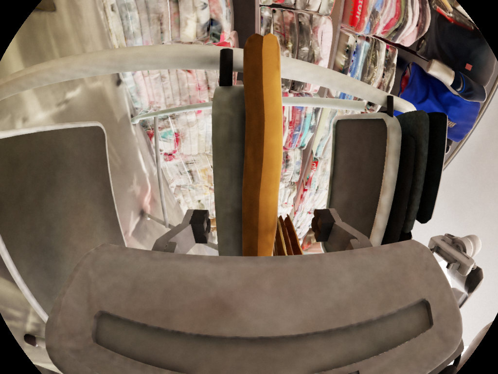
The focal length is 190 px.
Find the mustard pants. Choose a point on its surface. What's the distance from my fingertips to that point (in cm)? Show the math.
Where the fingertips would meet: at (262, 216), depth ≈ 13.4 cm
Mustard pants: at (259, 233), depth ≈ 12.3 cm
Forward = object depth - fingertip depth = 12.3 - 13.4 = -1.1 cm
Right of the fingertips ≈ -0.2 cm
Down from the fingertips ≈ 1.0 cm
Straight-line distance = √(forward² + right² + down²) = √((-1.1)² + (-0.2)² + 1.0²) = 1.5 cm
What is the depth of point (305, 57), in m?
0.510
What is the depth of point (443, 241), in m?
0.391
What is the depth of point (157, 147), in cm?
60.6
